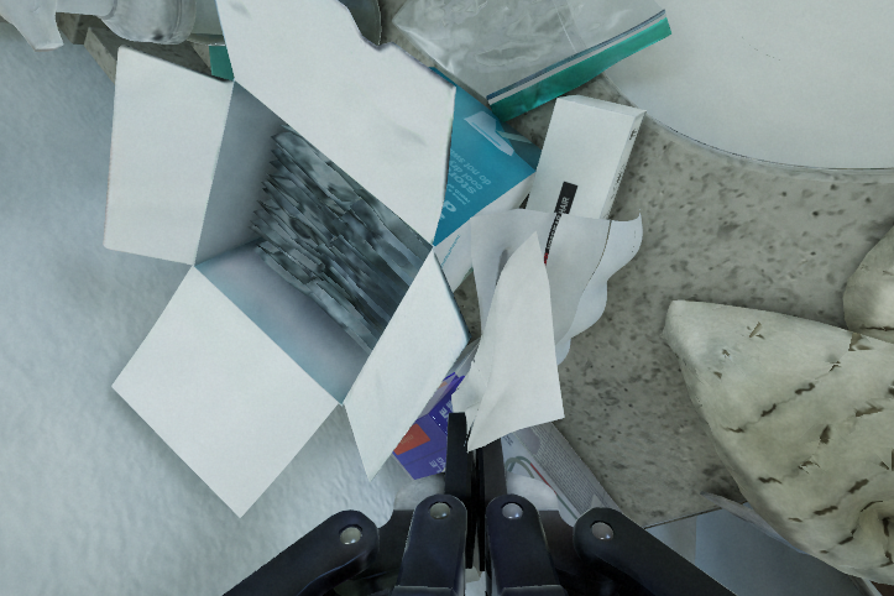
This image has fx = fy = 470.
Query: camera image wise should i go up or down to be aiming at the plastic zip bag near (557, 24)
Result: up
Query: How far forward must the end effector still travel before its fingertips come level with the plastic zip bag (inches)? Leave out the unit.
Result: 5.8
